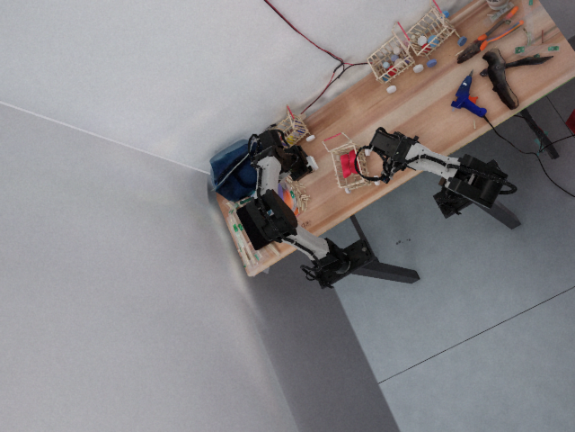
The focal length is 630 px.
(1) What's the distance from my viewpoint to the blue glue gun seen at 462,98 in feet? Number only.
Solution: 6.3
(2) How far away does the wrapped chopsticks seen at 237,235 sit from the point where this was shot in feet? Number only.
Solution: 7.4
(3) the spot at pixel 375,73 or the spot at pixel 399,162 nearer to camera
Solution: spot at pixel 399,162
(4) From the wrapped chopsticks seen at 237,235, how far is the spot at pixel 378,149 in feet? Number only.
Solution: 2.3
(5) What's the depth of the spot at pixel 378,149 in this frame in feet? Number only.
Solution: 5.8
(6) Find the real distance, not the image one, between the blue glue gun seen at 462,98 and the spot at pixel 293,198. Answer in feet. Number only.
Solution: 2.1
